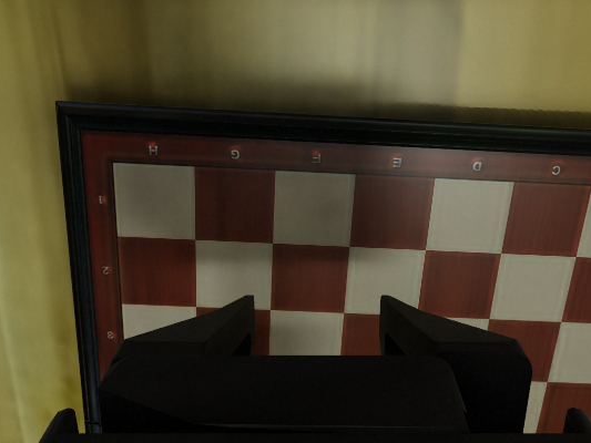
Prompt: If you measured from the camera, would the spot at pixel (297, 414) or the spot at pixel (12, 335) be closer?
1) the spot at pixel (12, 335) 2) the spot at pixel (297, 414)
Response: 2)

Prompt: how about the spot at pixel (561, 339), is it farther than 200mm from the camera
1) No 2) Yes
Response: 2)

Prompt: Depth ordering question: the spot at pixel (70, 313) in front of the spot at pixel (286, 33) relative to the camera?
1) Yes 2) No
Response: 2)

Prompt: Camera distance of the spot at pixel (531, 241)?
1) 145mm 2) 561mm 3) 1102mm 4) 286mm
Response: 4)

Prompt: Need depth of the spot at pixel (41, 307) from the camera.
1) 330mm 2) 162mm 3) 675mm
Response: 1)

